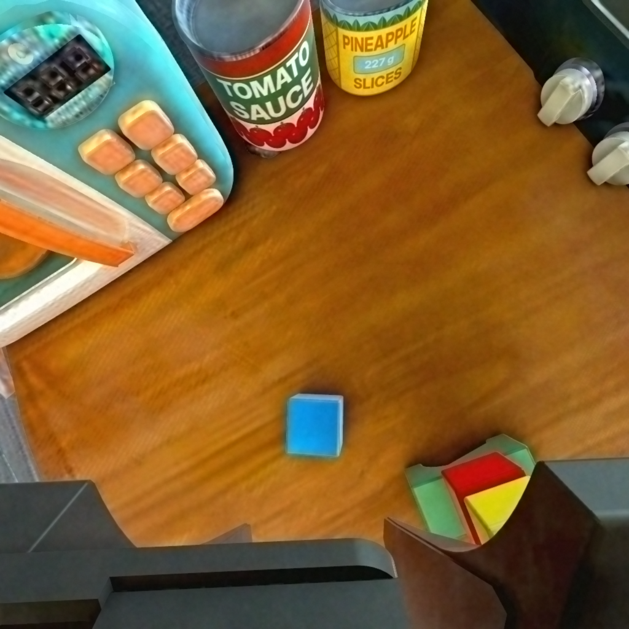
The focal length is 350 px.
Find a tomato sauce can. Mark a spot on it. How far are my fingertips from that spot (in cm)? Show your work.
Where the fingertips would meet: pixel (317, 529), depth ≈ 14.4 cm
Tomato sauce can: pixel (277, 104), depth ≈ 20.2 cm
Forward = object depth - fingertip depth = 20.2 - 14.4 = 5.8 cm
Right of the fingertips ≈ -2.2 cm
Down from the fingertips ≈ -21.0 cm
Straight-line distance = √(forward² + right² + down²) = √(5.8² + (-2.2)² + (-21.0)²) = 21.9 cm
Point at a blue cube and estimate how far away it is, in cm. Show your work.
Pixel: (321, 438)
Edge pixels: (313, 455), (316, 394)
Size in the image = √((316 - 313)² + (455 - 394)²) = 61 px
Real size ≈ 3.4 cm
Depth = focal length × real size / size in the image = 350 × 3.4 / 61 = 19.5 cm
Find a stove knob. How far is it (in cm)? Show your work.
Pixel: (566, 88)
Edge pixels: (549, 78), (577, 119)
Size in the image = √((577 - 549)² + (119 - 78)²) = 50 px
Real size ≈ 2.9 cm
Depth = focal length × real size / size in the image = 350 × 2.9 / 50 = 20.3 cm
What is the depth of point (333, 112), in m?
0.243
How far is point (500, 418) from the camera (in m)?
0.205
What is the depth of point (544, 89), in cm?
21.1
